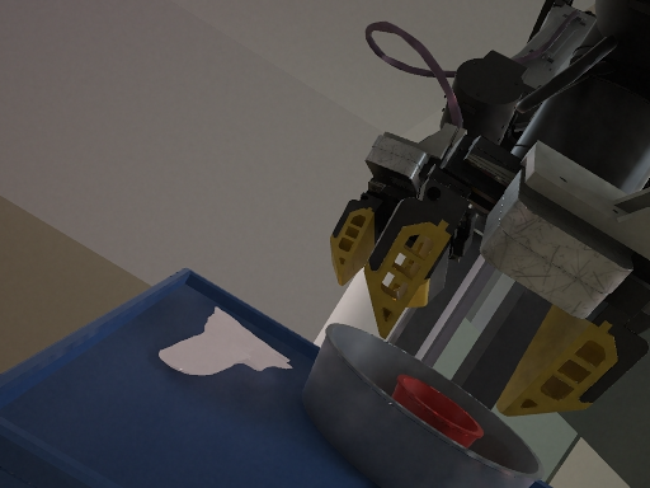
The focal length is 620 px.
Camera distance of pixel column 112, row 399? (in millimeters) Use a full sentence.
Answer:
The distance between the camera and pixel column 112, row 399 comes out to 298 millimetres.
Give the depth of the white cloth at column 220, row 329 relative to the camera. (in millimeters) Use a full sentence.
Answer:
Measured from the camera, the white cloth at column 220, row 329 is 452 millimetres away.
camera to pixel column 497, row 441 longer than camera to pixel column 187, row 398? True or false?
Answer:
True
For this image, determine the depth of pixel column 106, row 435. (in millimeters) Use a full sentence.
Answer:
The camera sees pixel column 106, row 435 at a depth of 268 millimetres.
What's the length of the vector from the white cloth at column 220, row 329 to pixel column 621, row 210? (in millimeters) Use a full sentence.
Answer:
The segment joining the white cloth at column 220, row 329 and pixel column 621, row 210 has a length of 309 millimetres.
